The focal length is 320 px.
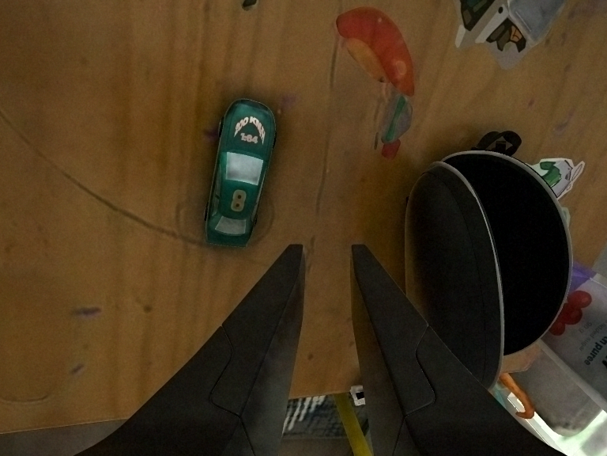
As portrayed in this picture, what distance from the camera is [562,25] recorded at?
0.17m

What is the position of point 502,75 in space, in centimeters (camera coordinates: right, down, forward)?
(11.5, -8.8, 17.5)

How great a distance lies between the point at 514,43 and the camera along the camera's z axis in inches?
6.62

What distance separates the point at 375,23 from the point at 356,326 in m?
0.14

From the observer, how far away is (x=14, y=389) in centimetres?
19.0

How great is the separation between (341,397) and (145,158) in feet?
4.92

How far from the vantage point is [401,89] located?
165mm

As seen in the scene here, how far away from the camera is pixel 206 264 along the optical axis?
0.18 m

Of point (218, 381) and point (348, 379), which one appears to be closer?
point (218, 381)

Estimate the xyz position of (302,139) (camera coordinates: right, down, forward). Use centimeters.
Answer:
(0.0, -4.5, 16.6)

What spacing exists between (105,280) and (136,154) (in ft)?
0.23

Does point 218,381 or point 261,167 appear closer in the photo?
point 218,381

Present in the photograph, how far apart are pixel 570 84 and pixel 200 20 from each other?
0.22 metres

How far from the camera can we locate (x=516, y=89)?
181 millimetres

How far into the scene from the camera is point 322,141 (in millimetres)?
168

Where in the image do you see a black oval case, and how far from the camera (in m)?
(488, 285), 0.137 m

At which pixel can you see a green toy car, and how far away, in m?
[239,177], 0.146 m

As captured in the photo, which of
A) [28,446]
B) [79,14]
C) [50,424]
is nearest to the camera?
[79,14]

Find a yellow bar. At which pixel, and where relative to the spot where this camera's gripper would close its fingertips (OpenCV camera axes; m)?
(363,449), offset (0.229, 0.843, 1.118)

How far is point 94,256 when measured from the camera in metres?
0.17
